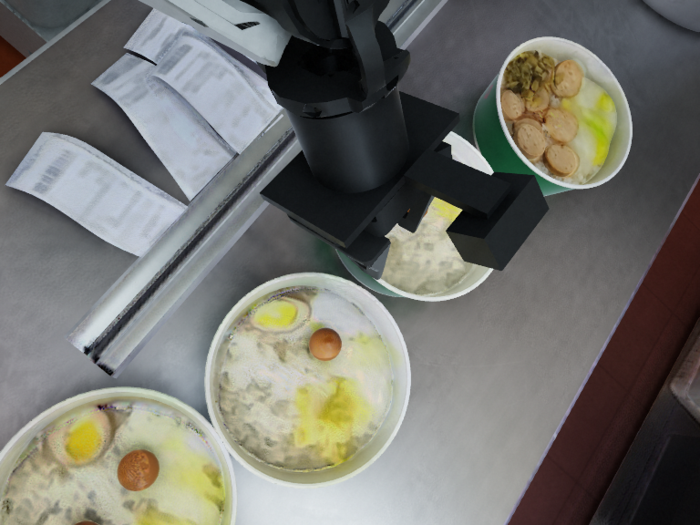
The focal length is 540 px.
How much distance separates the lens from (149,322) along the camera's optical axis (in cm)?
43.4

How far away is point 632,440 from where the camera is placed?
1476 millimetres

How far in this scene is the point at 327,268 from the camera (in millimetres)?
508

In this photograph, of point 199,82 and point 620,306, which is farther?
point 620,306

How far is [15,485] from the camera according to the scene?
370 millimetres

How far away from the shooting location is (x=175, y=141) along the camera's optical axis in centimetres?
48.2

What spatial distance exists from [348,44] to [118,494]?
13.61 inches

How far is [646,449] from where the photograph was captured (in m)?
1.38

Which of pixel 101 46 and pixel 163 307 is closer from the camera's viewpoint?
pixel 163 307

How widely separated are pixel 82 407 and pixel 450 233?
0.29 meters

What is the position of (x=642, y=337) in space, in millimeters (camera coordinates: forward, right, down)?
(1551, 836, 215)

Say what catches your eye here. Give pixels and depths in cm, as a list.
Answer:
- green bowl (509, 159): 54.1 cm
- white order ticket (94, 186): 44.9 cm
- metal rail (180, 257): 45.1 cm
- egg soup bowl (10, 452): 35.5 cm

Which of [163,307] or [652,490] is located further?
[652,490]

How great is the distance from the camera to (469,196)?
253 mm

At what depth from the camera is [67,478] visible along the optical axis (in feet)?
1.23

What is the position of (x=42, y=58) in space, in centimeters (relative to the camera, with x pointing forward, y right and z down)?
(46.5, -26.4, -17.5)

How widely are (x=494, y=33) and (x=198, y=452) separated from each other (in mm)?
538

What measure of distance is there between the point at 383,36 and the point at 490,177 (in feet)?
0.27
